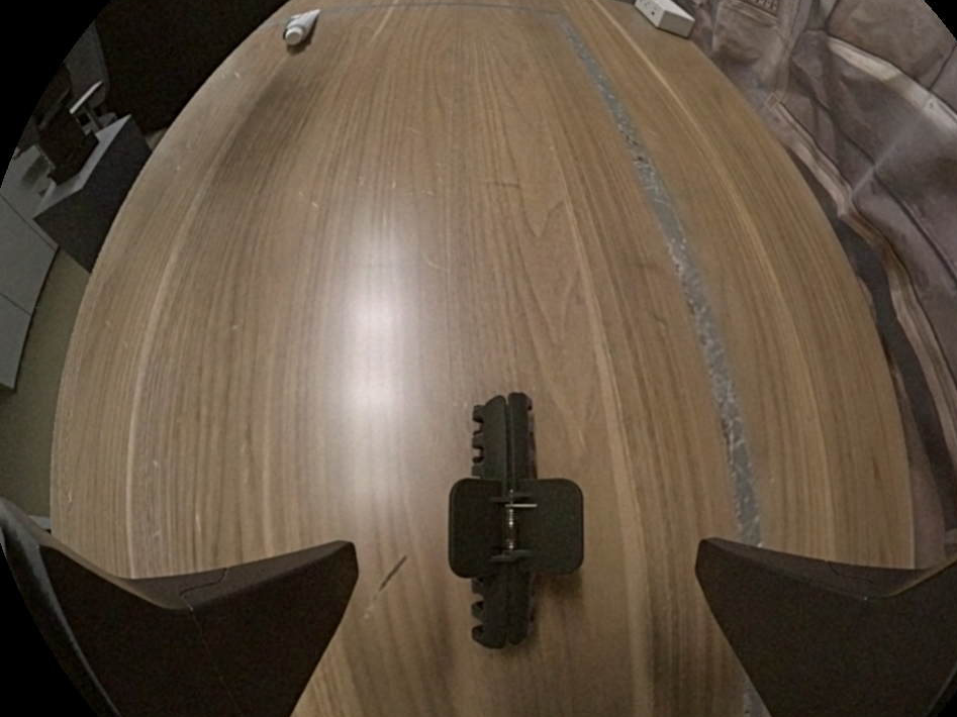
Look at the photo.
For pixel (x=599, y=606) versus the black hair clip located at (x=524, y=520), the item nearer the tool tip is the black hair clip located at (x=524, y=520).
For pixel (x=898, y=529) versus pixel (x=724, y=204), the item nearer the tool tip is pixel (x=724, y=204).
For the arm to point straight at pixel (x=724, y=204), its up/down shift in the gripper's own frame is 7.4 inches up.
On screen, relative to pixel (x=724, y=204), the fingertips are lower.
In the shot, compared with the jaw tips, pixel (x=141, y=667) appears lower.
